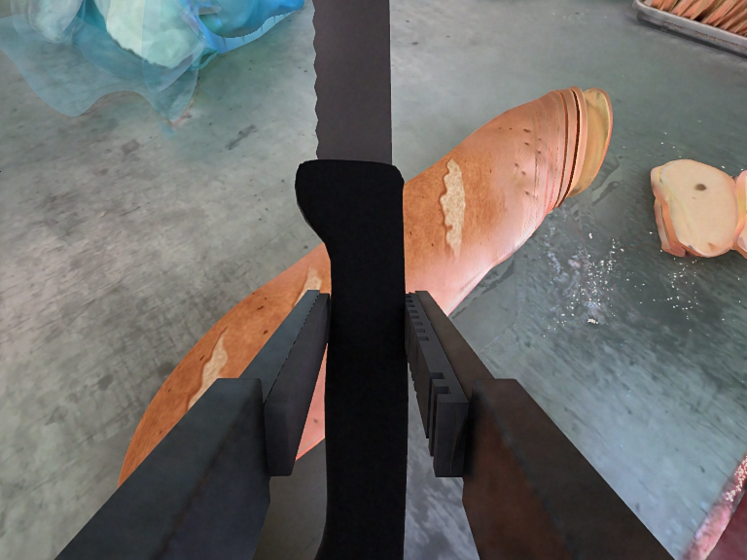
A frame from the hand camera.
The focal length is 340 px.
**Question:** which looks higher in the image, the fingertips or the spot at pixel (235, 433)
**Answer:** the fingertips

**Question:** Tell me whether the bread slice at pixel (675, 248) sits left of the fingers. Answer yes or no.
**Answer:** no

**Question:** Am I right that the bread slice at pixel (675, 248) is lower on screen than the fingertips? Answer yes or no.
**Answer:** no

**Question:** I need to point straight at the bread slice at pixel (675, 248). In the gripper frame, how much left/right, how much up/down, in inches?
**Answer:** right by 11.0in and down by 0.6in

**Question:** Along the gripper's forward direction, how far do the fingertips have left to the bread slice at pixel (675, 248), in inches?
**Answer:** 8.3in

